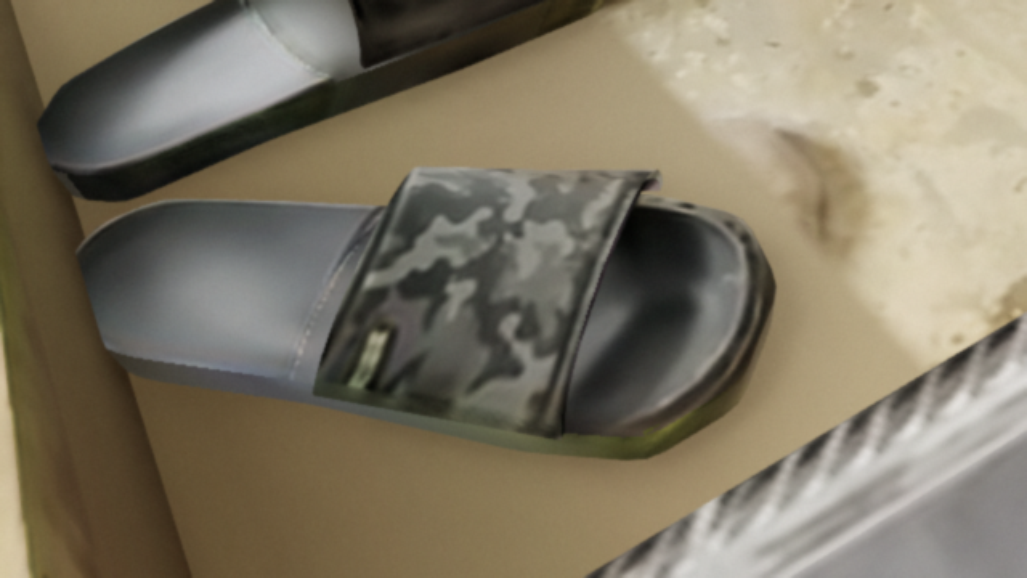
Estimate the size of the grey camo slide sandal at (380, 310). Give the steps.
Physical size ≈ 27.8 cm
Opposite edges: (91, 306), (773, 317)
Size in pixels = √((773 - 91)² + (317 - 306)²) = 682 px
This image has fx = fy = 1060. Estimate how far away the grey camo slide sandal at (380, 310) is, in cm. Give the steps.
Distance from the camera = focal length × physical size / size in pixels = 1060 × 27.8 / 682 = 43.2 cm
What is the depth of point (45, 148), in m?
0.50
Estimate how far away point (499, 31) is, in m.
0.51
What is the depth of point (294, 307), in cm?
43.1
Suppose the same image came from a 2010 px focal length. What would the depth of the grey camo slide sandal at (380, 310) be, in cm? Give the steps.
Distance from the camera = focal length × physical size / size in pixels = 2010 × 27.8 / 682 = 81.9 cm
